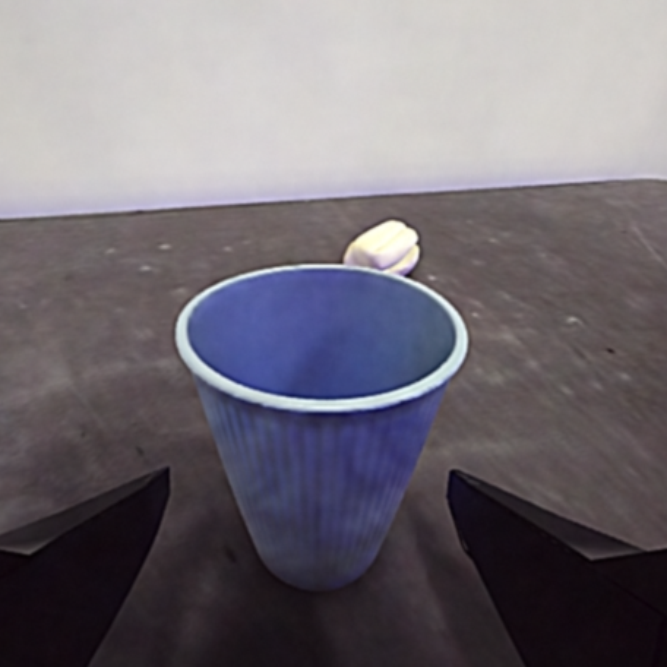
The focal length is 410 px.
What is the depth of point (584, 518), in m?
0.183
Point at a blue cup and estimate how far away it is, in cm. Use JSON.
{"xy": [304, 473], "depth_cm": 10.4}
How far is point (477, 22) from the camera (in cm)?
60.9
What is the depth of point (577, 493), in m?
0.194
